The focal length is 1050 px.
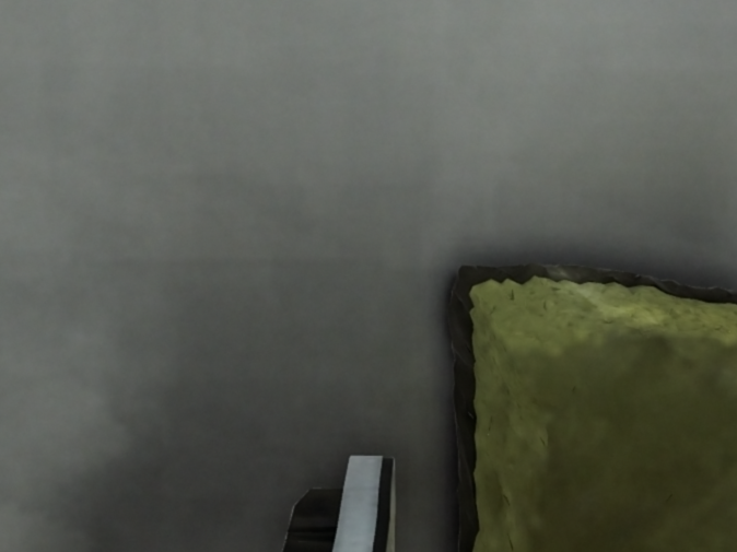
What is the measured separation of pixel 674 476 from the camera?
0.151m

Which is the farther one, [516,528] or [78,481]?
[78,481]

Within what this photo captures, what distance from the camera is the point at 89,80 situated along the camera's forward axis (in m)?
0.160

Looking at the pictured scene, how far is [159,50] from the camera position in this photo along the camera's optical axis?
15.8 centimetres

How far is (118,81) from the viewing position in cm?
16.0

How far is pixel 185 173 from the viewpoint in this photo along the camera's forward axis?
163 millimetres

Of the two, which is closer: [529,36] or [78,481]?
[529,36]

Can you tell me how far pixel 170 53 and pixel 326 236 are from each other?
0.117 feet

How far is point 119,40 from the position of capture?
15.8 cm

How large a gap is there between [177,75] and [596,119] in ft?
0.206

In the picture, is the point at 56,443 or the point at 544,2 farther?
the point at 56,443

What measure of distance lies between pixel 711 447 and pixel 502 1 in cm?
7.1

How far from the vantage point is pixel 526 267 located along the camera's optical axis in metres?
0.157

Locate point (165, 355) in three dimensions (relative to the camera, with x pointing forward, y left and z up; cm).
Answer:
(17.0, 3.3, -1.3)

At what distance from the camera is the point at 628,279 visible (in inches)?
6.15

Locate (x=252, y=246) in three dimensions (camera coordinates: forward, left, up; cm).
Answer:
(16.5, 1.8, 0.5)
